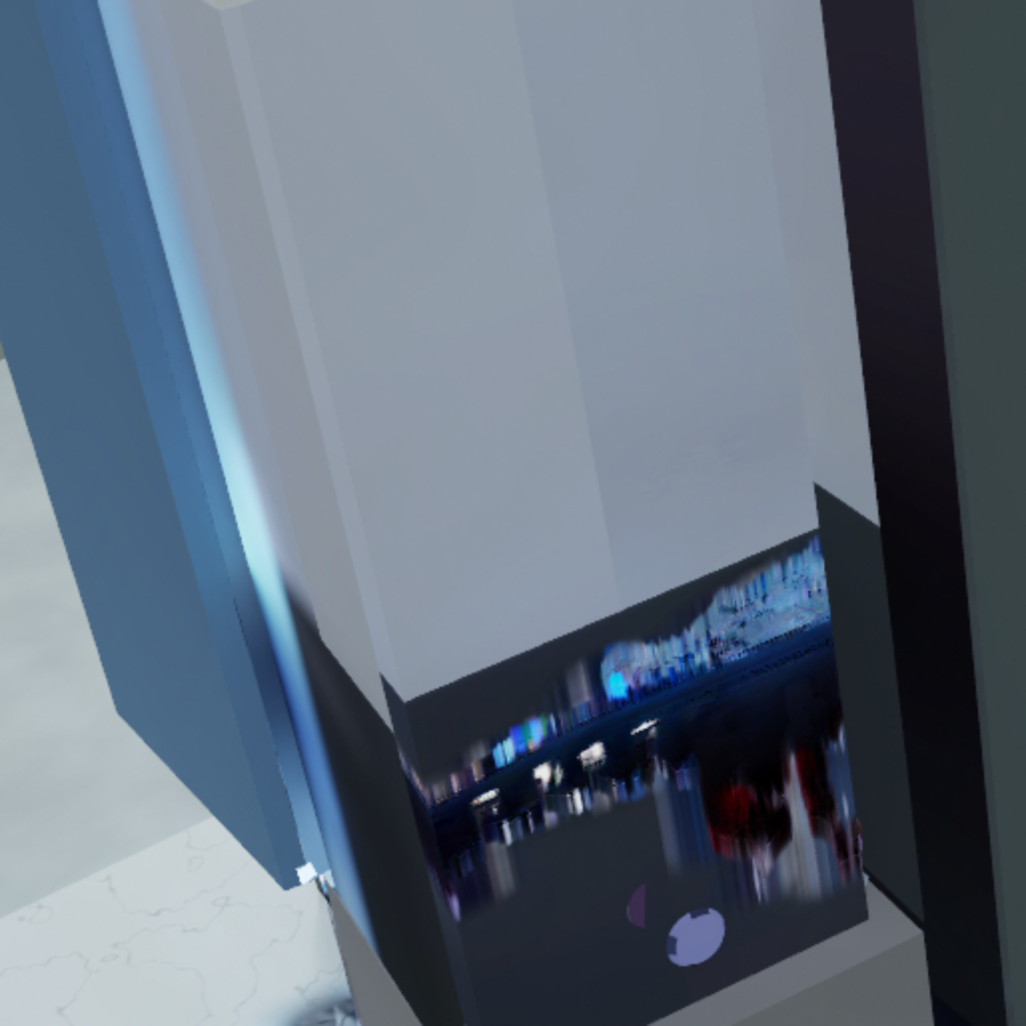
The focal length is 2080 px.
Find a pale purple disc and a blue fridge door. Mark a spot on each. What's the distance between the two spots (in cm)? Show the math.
Pale purple disc: pixel (707, 927), depth ~ 214.7 cm
Blue fridge door: pixel (180, 661), depth ~ 244.5 cm
Offset across the image ~ 63.3 cm
Depth offset = 244.5 - 214.7 = 29.8 cm
Total distance = sqrt(offset across the image**2 + depth offset**2) = sqrt(63.3**2 + 29.8**2) = 70.0 cm
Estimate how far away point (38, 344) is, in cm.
243.7
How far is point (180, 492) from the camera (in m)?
2.203
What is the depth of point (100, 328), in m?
2.190
